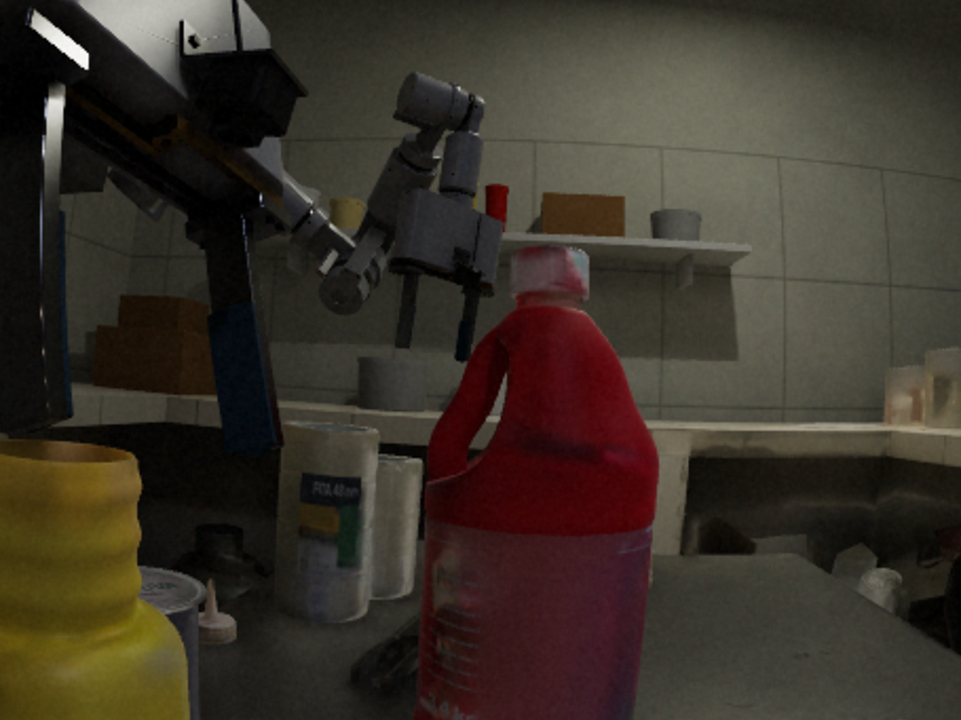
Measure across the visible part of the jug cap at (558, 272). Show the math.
Real size ≈ 4.5 cm
Opposite edges: (511, 271), (588, 273)
Size in the image = √((588 − 511)² + (273 − 271)²) = 77 px
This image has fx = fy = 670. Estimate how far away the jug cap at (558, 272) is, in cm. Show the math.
Distance = focal length × real size ÷ size in the image = 670 × 4.5 ÷ 77 = 39.2 cm
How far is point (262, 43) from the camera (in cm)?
28.1
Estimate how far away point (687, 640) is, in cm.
53.6
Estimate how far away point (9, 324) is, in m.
0.134
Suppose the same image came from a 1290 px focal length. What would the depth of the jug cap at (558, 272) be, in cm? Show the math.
Distance = focal length × real size ÷ size in the image = 1290 × 4.5 ÷ 77 = 75.4 cm
